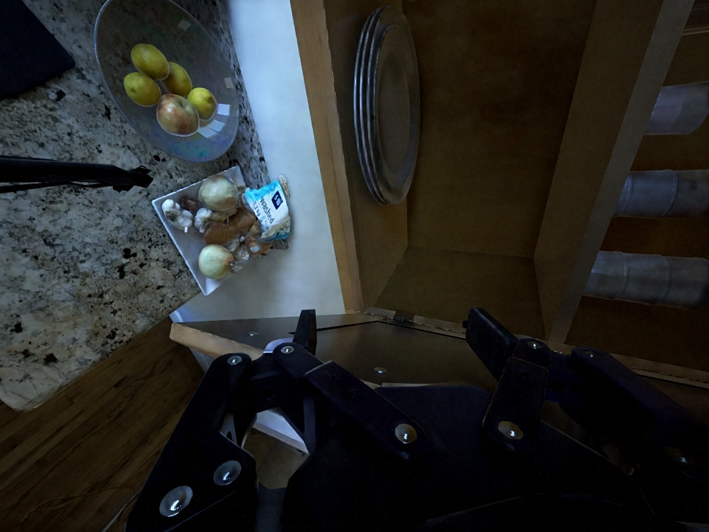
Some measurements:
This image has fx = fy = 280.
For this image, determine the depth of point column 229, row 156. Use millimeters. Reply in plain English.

In this image, the depth of point column 229, row 156 is roughly 807 mm.

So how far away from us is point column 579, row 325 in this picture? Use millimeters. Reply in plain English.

The range from the camera to point column 579, row 325 is 454 mm.

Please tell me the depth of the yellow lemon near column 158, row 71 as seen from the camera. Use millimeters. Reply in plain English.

The z-distance from the camera to the yellow lemon near column 158, row 71 is 547 mm.

